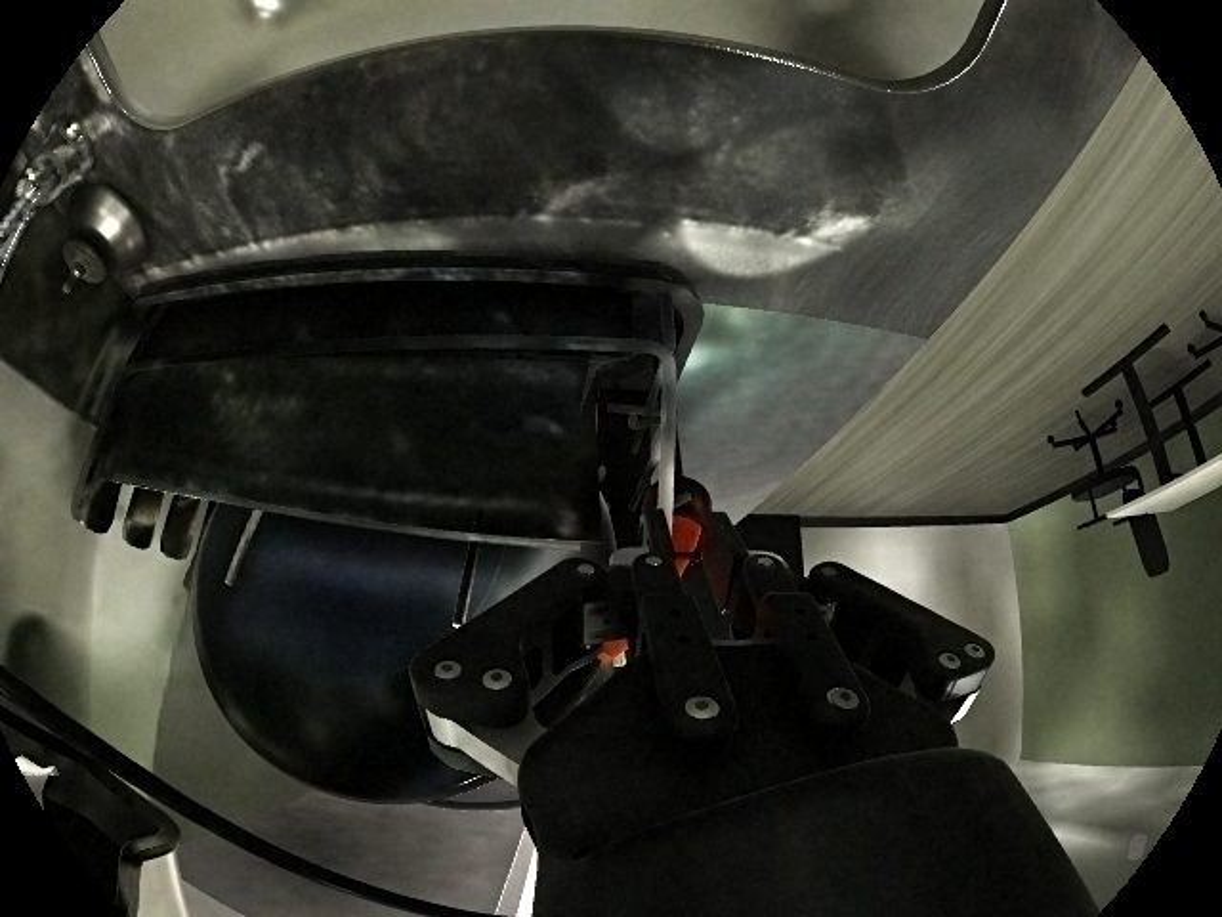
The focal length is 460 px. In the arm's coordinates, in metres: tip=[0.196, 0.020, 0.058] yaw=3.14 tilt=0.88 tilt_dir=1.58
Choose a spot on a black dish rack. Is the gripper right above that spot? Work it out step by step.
Black dish rack: pixel (449, 415)
Where the gripper would land: (670, 259)
Offset right in the picture ~ -0.102 m
Offset up in the picture ~ -0.015 m
Picture right, in the arm's axes = (cos(yaw), sin(yaw)) = (cos(3.14), sin(3.14)) = (-1.000, 0.002)
Picture up, in the arm's axes = (-sin(yaw), cos(yaw)) = (-0.002, -1.000)
Move = offset right * picture right + offset up * picture up = -0.102 * (-1.000, 0.002) + (-0.015) * (-0.002, -1.000) = (0.102, 0.015) m
New position = tip + move = (0.196, 0.020) + (0.102, 0.015) = (0.298, 0.035) m
Length of the move = sqrt(0.102**2 + 0.015**2) = 0.103 m
Lined up (within 0.02 m)? 0.103 >= 0.02, so no
